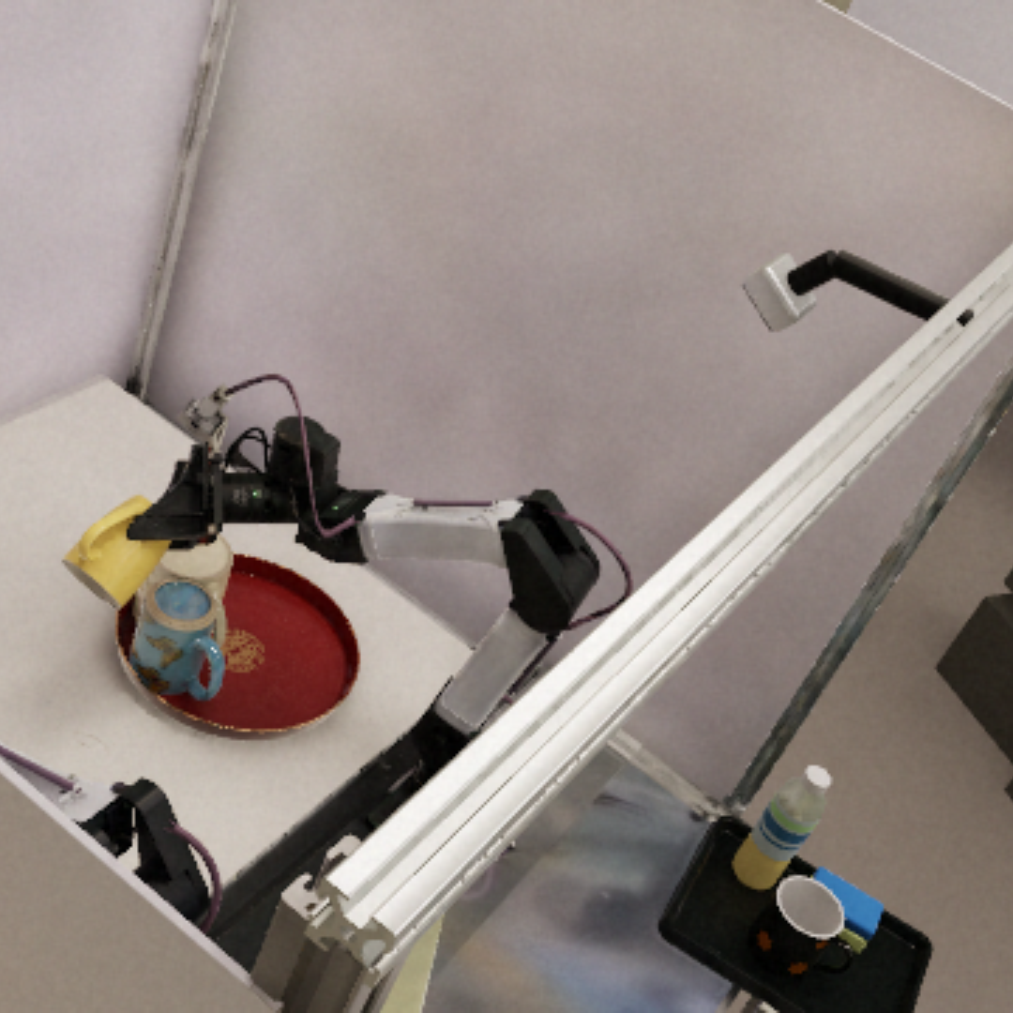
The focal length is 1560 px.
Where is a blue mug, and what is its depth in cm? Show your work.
Pixel: (164, 651)
Edge pixels: (172, 694), (189, 579)
Span in the image = sqrt((189 - 172)**2 + (694 - 579)**2) = 116 px
True span ~ 13.7 cm
Distance = focal length * true span / span in the image = 1560 * 13.7 / 116 = 184.2 cm
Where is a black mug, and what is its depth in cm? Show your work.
Pixel: (797, 915)
Edge pixels: (792, 878), (805, 975)
Span in the image = sqrt((805 - 792)**2 + (975 - 878)**2) = 98 px
True span ~ 11.0 cm
Distance = focal length * true span / span in the image = 1560 * 11.0 / 98 = 175.1 cm
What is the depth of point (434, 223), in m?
1.931
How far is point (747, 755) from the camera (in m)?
1.986
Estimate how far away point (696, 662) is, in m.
1.972
